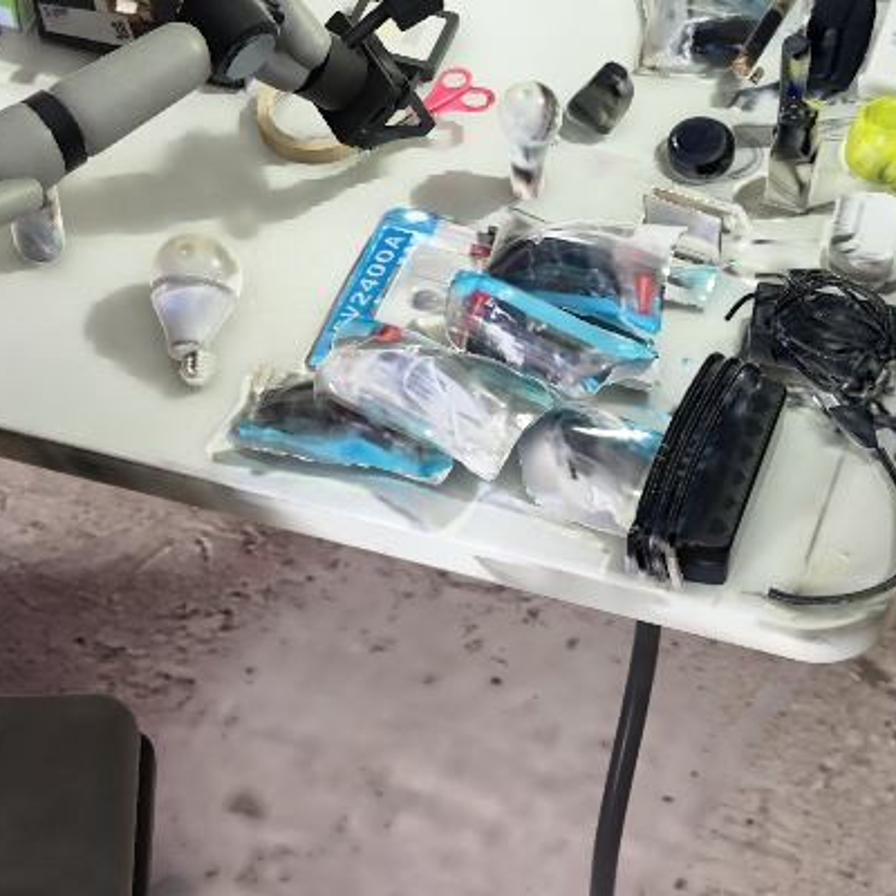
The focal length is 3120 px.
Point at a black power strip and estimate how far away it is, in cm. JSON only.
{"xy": [726, 467], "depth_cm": 234.7}
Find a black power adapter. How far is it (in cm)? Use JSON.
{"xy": [874, 352], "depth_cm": 241.5}
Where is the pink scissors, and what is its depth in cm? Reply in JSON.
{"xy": [446, 101], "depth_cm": 258.8}
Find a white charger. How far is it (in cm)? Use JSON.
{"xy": [870, 249], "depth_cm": 250.6}
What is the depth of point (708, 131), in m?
2.60
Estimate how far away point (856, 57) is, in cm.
265.6
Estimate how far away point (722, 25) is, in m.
2.65
